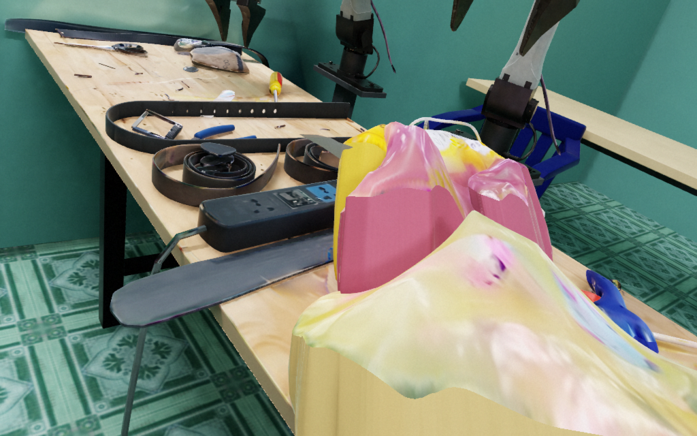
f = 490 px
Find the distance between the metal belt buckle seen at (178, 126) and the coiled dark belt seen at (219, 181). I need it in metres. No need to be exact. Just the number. 0.19
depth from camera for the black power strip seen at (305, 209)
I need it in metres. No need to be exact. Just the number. 0.53
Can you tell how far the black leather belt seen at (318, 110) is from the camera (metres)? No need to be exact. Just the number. 0.92
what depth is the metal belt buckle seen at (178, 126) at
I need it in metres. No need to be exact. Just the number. 0.69
